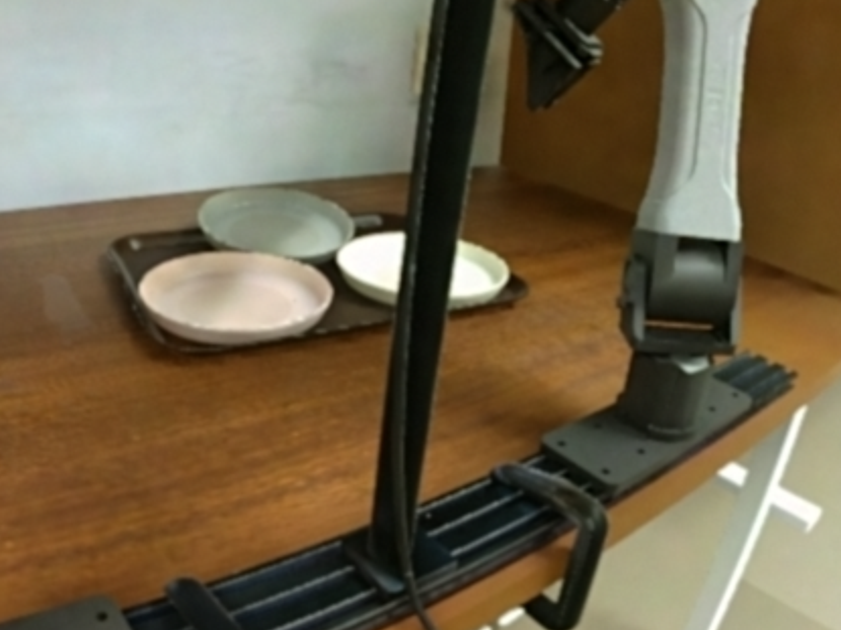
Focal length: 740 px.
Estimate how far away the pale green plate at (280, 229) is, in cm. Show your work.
Physical span: about 18.7 cm
Opposite edges: (199, 211), (352, 236)
Span in the image = sqrt((352 - 199)^2 + (236 - 211)^2) = 155 px
Depth = focal length * physical span / span in the image = 740 * 18.7 / 155 = 89.3 cm
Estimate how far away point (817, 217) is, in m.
0.959
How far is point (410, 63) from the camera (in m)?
1.225
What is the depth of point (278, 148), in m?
1.109
